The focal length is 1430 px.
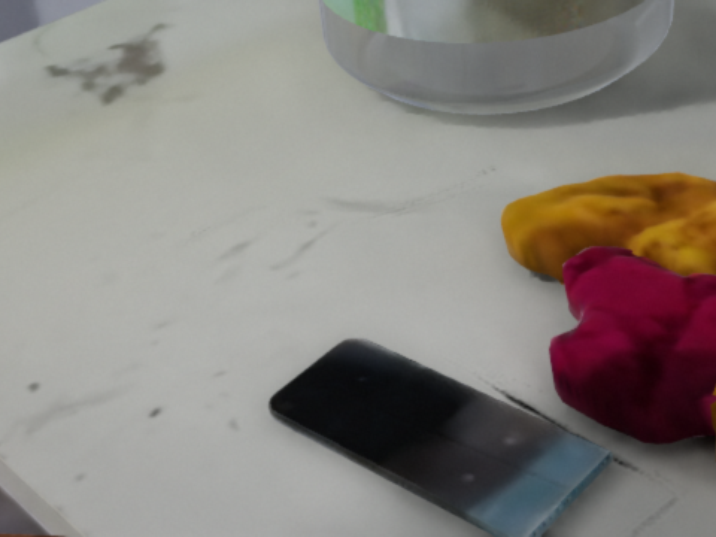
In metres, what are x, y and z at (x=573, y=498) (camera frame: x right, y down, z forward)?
(0.062, 0.066, 0.407)

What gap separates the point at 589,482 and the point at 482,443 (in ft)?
0.11

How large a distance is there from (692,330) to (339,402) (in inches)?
4.39

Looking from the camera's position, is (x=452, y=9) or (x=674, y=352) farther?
(x=452, y=9)

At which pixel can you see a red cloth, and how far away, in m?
(657, 315), 0.438 m

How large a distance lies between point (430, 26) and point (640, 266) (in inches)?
5.98

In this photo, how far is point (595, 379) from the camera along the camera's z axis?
0.42 m

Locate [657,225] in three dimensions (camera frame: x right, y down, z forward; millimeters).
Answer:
(100, -14, 475)

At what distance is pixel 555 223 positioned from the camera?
1.594ft

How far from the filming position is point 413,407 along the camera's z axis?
44.3cm

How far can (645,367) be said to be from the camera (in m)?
0.42

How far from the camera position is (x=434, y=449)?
0.43 m

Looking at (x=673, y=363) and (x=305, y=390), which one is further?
(x=305, y=390)

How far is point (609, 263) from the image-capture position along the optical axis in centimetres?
46.2

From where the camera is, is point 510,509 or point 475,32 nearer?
point 510,509

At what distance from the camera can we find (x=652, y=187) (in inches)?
19.60

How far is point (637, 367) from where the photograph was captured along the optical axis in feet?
1.39

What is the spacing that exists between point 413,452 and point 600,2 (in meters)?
0.22
